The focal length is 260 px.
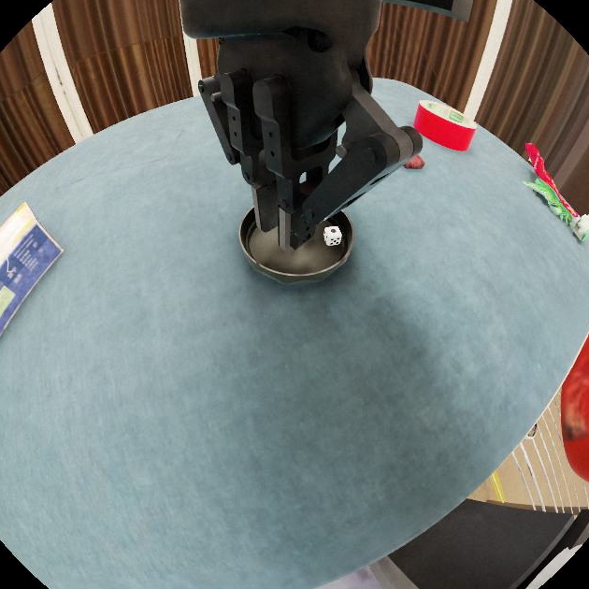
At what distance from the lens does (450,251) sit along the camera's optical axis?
0.201 metres

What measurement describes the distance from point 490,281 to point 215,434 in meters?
0.241

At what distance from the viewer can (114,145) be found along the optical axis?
31.3 centimetres

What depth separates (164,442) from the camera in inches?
4.91

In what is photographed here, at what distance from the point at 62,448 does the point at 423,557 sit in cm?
36.4

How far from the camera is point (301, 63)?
0.207 feet

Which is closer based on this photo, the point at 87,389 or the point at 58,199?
the point at 87,389

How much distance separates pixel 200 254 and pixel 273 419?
13.1 centimetres

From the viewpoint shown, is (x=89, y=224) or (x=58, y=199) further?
(x=58, y=199)

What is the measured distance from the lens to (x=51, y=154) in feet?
1.556

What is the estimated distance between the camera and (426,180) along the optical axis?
0.831 feet

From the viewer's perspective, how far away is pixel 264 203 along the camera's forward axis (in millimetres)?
154

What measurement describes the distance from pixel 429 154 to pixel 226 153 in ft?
0.949

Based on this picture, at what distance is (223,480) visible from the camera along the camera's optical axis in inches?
4.59

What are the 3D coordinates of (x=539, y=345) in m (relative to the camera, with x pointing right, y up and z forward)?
(0.214, -0.044, 0.155)

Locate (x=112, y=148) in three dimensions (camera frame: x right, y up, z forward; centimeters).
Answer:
(-29.4, 23.8, 30.8)

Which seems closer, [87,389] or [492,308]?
[87,389]

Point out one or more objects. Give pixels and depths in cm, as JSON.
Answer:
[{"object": "colourful feather shuttlecock", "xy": [561, 208], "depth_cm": 25.2}, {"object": "red tape roll", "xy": [456, 131], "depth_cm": 28.1}]
